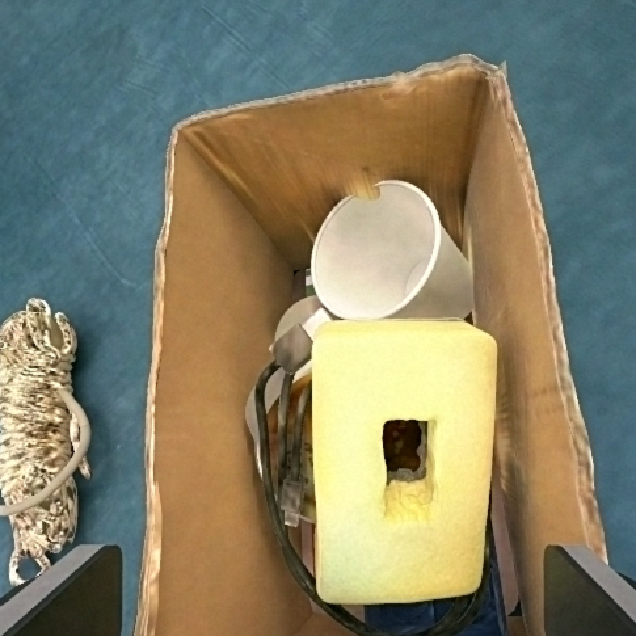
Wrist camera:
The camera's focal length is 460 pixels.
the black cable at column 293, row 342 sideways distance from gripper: left: 2.1 centimetres
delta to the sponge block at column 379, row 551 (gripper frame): right: 1.5 centimetres, down: 3.4 centimetres and forward: 8.2 centimetres
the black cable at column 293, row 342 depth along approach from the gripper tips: 9.9 centimetres
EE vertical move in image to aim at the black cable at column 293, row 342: up
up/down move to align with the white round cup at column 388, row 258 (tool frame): up: 9.7 centimetres
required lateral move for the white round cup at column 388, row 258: right
